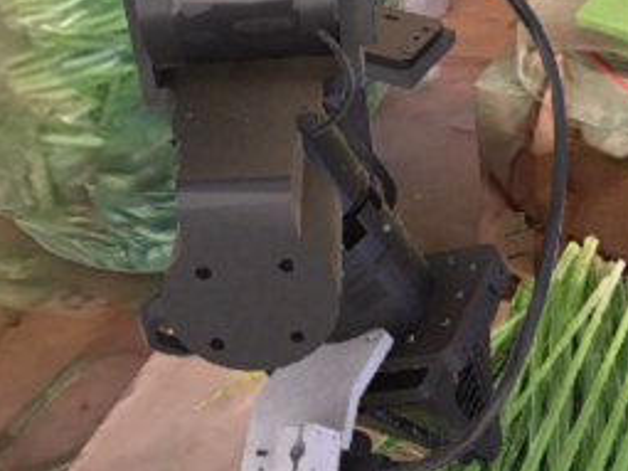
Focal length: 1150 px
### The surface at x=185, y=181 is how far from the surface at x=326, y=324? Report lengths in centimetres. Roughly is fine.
Roughly 7cm.

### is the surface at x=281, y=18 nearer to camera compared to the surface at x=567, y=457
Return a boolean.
True

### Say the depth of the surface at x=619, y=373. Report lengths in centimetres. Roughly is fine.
Roughly 60cm.

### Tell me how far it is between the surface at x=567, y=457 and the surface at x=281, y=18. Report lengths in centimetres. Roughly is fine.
Roughly 26cm.

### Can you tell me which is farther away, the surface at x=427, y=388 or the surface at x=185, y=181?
The surface at x=427, y=388.

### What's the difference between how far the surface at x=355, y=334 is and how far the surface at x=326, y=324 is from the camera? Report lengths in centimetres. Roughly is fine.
Roughly 9cm.

